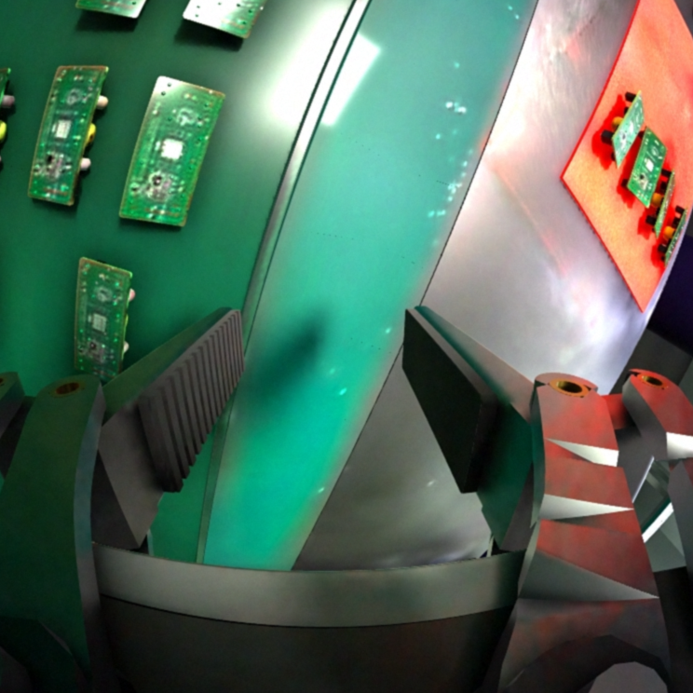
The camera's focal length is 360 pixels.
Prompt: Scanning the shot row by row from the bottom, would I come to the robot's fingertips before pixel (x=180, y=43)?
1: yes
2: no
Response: 1

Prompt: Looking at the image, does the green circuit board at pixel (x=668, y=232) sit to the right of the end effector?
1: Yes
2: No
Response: 1

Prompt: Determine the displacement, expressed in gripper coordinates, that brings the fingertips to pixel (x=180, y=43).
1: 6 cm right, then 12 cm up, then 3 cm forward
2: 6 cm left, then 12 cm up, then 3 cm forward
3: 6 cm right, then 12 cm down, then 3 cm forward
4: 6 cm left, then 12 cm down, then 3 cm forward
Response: 2

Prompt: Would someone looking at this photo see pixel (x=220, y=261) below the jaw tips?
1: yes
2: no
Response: 2

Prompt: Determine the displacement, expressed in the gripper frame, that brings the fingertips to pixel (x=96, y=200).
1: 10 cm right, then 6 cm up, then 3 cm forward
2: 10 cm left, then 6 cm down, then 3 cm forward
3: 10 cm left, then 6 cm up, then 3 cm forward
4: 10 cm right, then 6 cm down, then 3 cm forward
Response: 3

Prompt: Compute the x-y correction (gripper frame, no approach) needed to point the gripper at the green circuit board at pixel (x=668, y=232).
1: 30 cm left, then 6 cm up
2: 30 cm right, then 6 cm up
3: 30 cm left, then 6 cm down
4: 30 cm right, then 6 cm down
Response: 2

